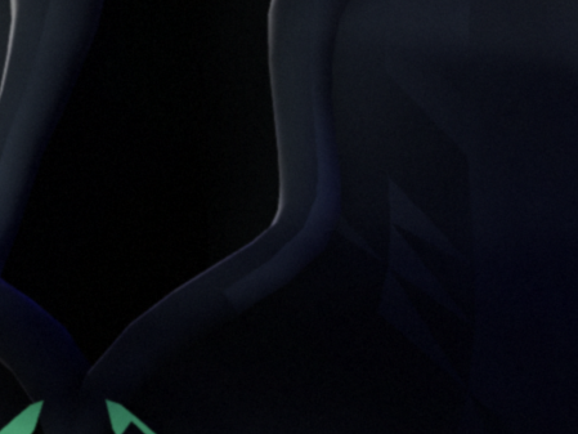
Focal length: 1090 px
Question: Estimate how far the surface at <183, 224> lies from the surface at <197, 393> in the physical scene. (Unit: millimetres)
Answer: The direct distance between the surface at <197, 393> and the surface at <183, 224> works out to 50mm.

Question: Estimate how far the surface at <84, 326> lies from the surface at <487, 174> in the physical scene. (Unit: millimetres)
Answer: The direct distance between the surface at <487, 174> and the surface at <84, 326> works out to 41mm.

Question: Estimate how far the surface at <289, 344> lies from the surface at <131, 34> in the physical scene. (Unit: millimetres)
Answer: The direct distance between the surface at <131, 34> and the surface at <289, 344> works out to 58mm.

